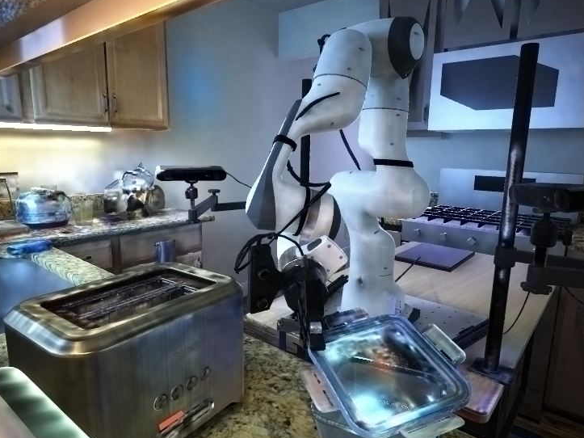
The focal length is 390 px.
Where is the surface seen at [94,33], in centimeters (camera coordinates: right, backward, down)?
(-15.3, -30.0, -14.3)

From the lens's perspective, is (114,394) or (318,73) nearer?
(114,394)

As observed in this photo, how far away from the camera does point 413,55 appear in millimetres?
772

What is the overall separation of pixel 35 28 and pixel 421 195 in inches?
28.64

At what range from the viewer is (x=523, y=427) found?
6.055 ft

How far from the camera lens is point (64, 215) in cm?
182.8

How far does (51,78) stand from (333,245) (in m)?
1.814

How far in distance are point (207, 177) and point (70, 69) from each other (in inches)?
54.99

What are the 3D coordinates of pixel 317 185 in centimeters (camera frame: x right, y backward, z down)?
(4.8, -74.8, -6.5)

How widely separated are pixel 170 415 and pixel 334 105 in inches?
22.16

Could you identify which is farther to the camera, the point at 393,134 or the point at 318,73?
the point at 393,134

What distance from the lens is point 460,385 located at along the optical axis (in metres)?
0.485

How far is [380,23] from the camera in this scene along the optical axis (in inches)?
30.71

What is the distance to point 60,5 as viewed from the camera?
30.6 cm

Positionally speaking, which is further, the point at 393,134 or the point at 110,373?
the point at 393,134

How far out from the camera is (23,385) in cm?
15.2

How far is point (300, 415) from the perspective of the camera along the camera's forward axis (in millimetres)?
565
